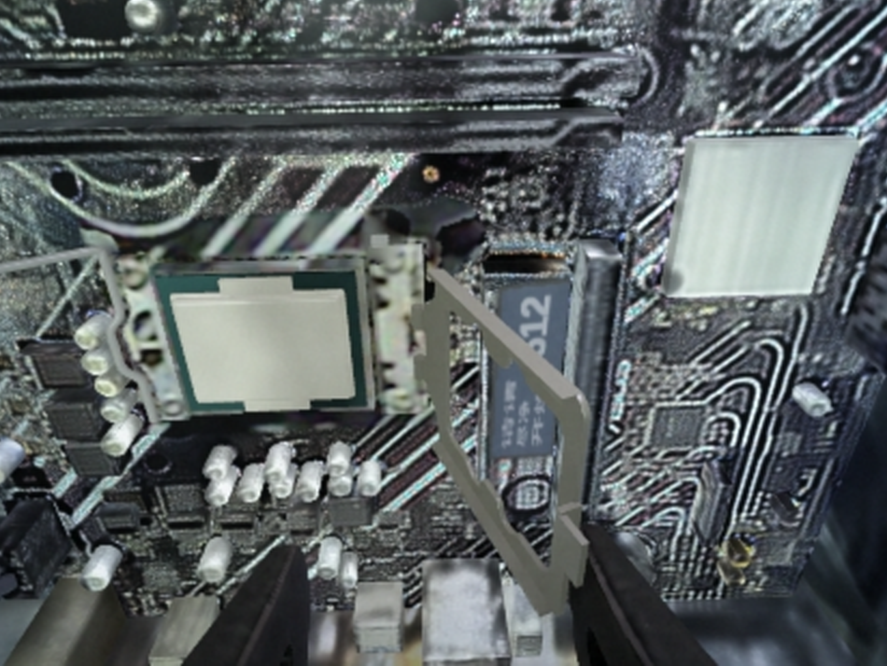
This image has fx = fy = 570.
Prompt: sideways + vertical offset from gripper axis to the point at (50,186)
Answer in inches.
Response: Left: 3.2 in, up: 1.9 in.

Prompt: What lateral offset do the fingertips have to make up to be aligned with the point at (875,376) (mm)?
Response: Right: 117 mm.

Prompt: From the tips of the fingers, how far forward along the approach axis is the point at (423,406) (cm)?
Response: About 5.3 cm.

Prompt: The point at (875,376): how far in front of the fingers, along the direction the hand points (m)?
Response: About 0.054 m.

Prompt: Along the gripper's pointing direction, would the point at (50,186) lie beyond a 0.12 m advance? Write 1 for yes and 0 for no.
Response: 0

